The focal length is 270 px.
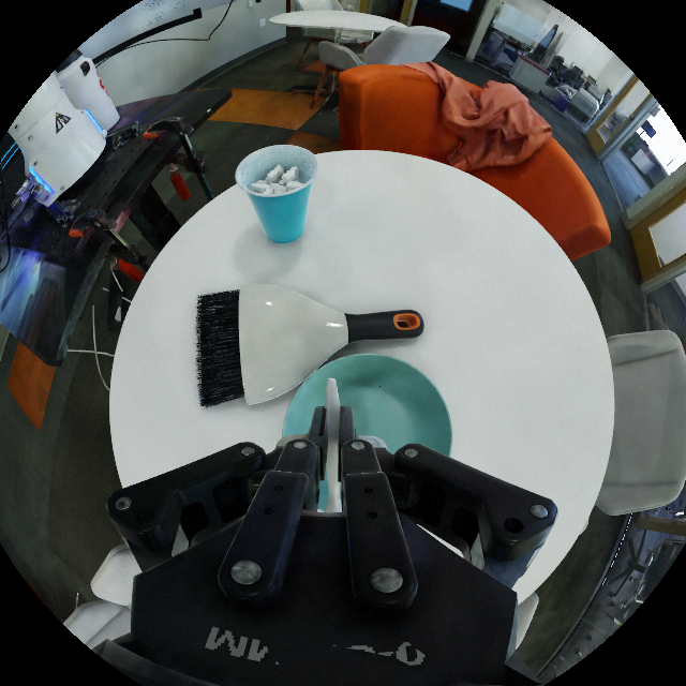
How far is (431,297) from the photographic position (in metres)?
0.365

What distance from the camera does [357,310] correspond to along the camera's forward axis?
350 millimetres

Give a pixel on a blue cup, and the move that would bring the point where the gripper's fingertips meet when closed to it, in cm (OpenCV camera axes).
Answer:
[287, 208], offset (-5.8, -19.6, 14.4)

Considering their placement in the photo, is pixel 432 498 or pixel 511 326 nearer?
pixel 432 498

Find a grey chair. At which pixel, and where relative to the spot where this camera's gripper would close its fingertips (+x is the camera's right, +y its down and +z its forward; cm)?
[403,40], offset (31.4, -158.9, 60.8)

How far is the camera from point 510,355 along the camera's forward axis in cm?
35.7

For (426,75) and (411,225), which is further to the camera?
(426,75)

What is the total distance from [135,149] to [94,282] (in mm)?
1291

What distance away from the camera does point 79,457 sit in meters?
0.838

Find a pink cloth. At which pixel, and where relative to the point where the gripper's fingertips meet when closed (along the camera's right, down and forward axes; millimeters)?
[496, 143], offset (552, -753, 542)

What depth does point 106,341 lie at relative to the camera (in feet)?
3.279

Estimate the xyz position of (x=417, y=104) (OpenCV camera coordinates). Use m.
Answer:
(0.252, -0.805, 0.652)

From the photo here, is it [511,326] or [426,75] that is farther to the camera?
[426,75]

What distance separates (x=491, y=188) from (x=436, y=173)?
128mm

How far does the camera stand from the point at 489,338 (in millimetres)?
360

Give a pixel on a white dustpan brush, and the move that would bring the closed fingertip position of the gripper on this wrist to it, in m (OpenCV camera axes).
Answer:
[277, 345], offset (-0.067, -0.039, 0.156)

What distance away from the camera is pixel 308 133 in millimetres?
1432

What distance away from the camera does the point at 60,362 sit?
0.756 ft

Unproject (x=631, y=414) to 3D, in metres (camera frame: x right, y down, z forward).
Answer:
(0.897, 0.221, 0.485)

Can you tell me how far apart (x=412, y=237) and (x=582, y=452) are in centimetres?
48.8

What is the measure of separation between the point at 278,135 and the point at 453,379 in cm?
186.7
